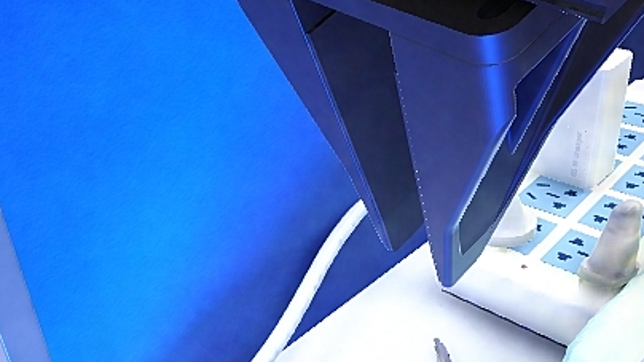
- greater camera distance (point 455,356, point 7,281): point 455,356
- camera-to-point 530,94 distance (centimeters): 13.5
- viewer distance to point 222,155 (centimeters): 28.2
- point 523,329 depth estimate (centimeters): 36.1
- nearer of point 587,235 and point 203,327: point 203,327
